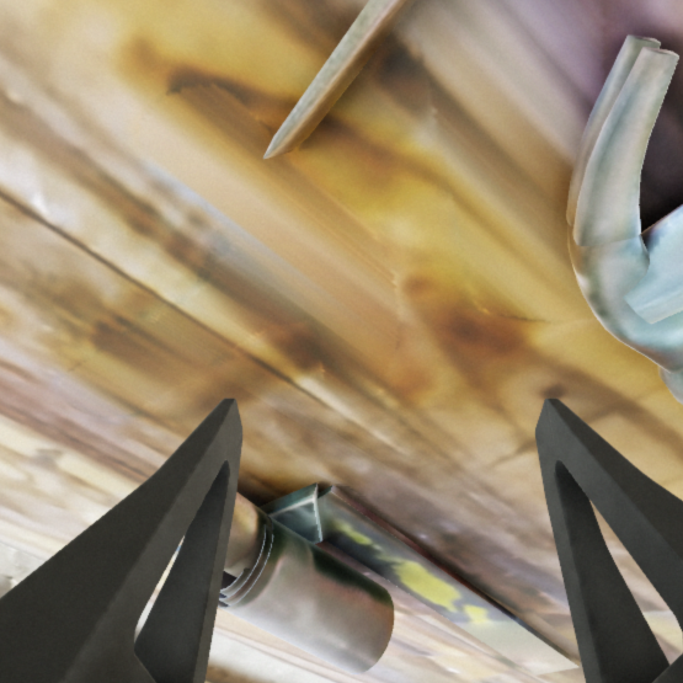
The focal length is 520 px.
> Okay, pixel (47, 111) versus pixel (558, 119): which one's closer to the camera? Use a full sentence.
Out of pixel (47, 111) and pixel (558, 119), closest to the camera is pixel (558, 119).
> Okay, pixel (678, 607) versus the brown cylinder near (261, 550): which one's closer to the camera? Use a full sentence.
Out of pixel (678, 607) and the brown cylinder near (261, 550), closest to the camera is pixel (678, 607).
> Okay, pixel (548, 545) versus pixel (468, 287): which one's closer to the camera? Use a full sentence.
Out of pixel (548, 545) and pixel (468, 287), closest to the camera is pixel (468, 287).
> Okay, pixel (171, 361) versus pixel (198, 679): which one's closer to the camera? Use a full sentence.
Out of pixel (171, 361) and pixel (198, 679), closest to the camera is pixel (198, 679).
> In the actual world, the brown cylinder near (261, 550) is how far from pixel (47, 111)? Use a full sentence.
The real-world distance between the brown cylinder near (261, 550) and pixel (47, 111) is approximately 23.4 cm.
